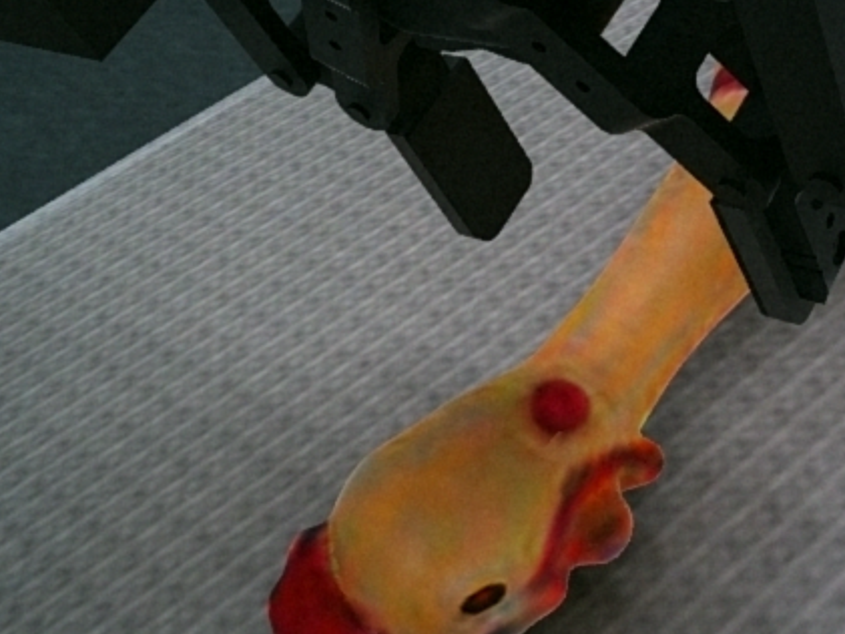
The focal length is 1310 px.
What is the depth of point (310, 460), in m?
0.299
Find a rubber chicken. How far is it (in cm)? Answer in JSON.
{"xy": [450, 514], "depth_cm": 21.9}
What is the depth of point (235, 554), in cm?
27.8
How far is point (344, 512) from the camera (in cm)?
22.7
